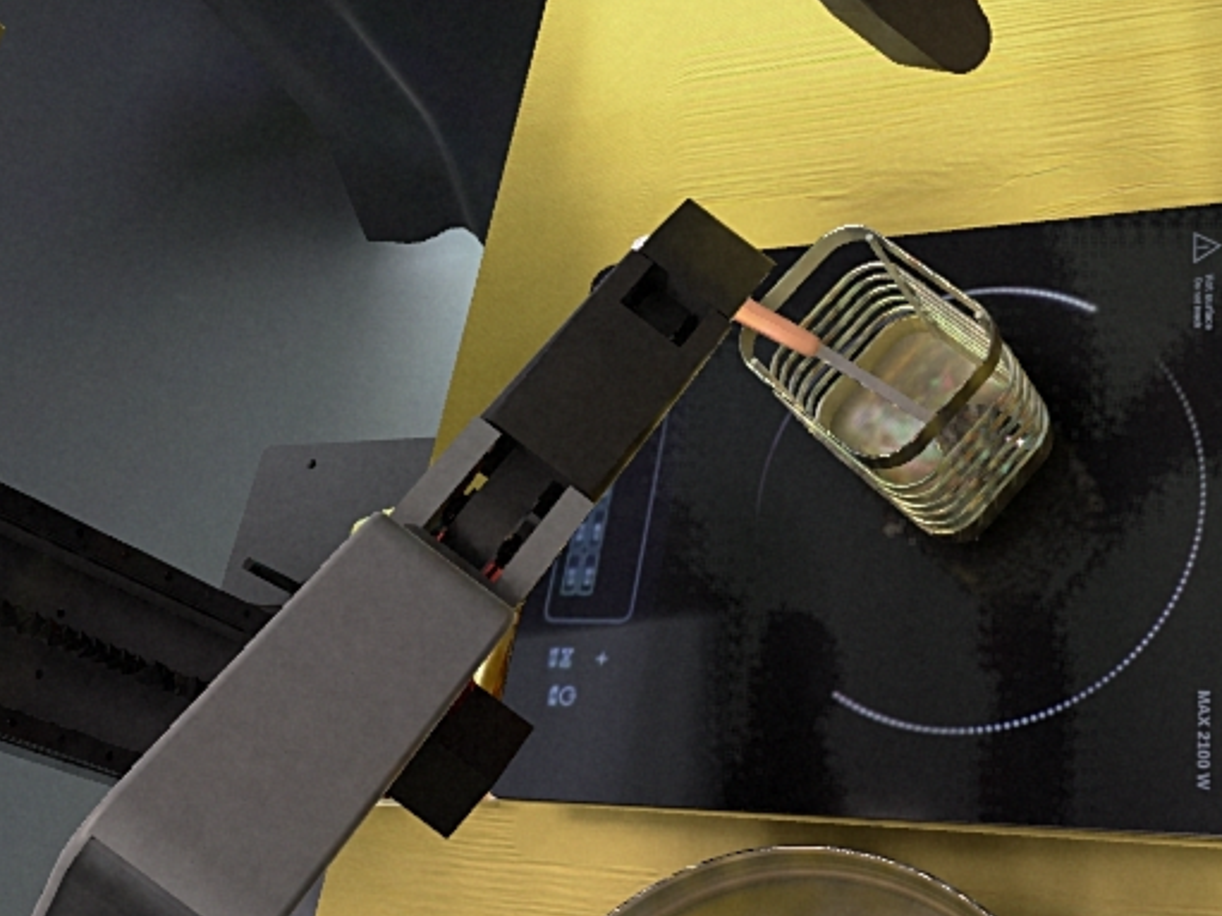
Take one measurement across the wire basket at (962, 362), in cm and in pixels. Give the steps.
Physical span ≈ 13.3 cm
Opposite edges: (786, 274), (1025, 482)
Span in the image = √((1025 - 786)² + (482 - 274)²) = 317 px
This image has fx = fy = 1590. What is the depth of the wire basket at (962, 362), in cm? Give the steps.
Distance from the camera = focal length × physical span / span in the image = 1590 × 13.3 / 317 = 66.7 cm
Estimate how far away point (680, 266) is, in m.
0.513
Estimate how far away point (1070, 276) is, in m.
0.723
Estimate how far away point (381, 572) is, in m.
0.387
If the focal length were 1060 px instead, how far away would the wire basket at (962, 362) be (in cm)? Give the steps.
Distance from the camera = focal length × physical span / span in the image = 1060 × 13.3 / 317 = 44.5 cm
